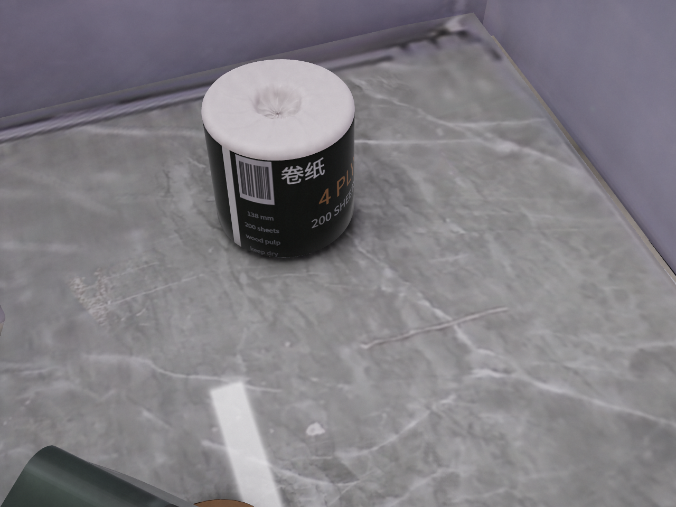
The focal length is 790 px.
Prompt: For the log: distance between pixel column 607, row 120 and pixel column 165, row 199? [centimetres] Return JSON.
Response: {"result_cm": 35}

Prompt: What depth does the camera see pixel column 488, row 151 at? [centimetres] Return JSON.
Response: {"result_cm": 64}

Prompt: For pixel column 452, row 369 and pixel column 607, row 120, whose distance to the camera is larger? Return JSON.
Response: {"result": "pixel column 607, row 120"}

